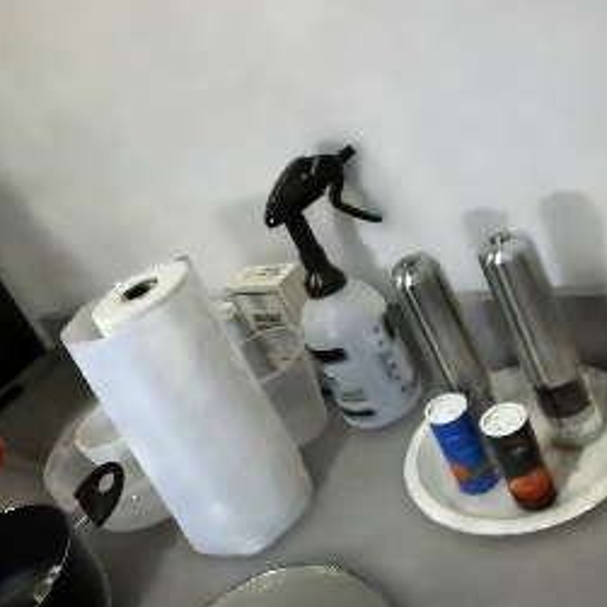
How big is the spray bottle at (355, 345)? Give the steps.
Real span ≈ 16.1 cm
Endpoints: (330, 295), (393, 420)
Span in the image = √((393 − 330)² + (420 − 295)²) = 140 px
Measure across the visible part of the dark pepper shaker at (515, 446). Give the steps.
Real span ≈ 9.8 cm
Endpoints: (497, 404), (542, 509)
Span in the image = √((542 − 497)² + (509 − 404)²) = 114 px
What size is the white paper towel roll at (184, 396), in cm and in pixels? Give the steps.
Real span ≈ 30.4 cm
Endpoints: (116, 285), (275, 541)
Span in the image = √((275 − 116)² + (541 − 285)²) = 301 px
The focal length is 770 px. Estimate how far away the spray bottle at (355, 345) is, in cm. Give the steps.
Distance from the camera = focal length × real span / span in the image = 770 × 16.1 / 140 = 88.6 cm
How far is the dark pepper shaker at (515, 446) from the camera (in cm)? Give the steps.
Distance from the camera = focal length × real span / span in the image = 770 × 9.8 / 114 = 66.2 cm
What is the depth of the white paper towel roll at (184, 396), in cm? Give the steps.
Distance from the camera = focal length × real span / span in the image = 770 × 30.4 / 301 = 77.8 cm
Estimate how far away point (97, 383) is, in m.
0.72
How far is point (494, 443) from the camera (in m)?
0.65
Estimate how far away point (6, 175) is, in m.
1.26
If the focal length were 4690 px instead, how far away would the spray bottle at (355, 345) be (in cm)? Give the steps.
Distance from the camera = focal length × real span / span in the image = 4690 × 16.1 / 140 = 539.4 cm
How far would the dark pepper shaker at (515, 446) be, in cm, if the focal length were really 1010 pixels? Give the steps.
Distance from the camera = focal length × real span / span in the image = 1010 × 9.8 / 114 = 86.8 cm
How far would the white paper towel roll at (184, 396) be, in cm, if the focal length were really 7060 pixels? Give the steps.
Distance from the camera = focal length × real span / span in the image = 7060 × 30.4 / 301 = 713.0 cm
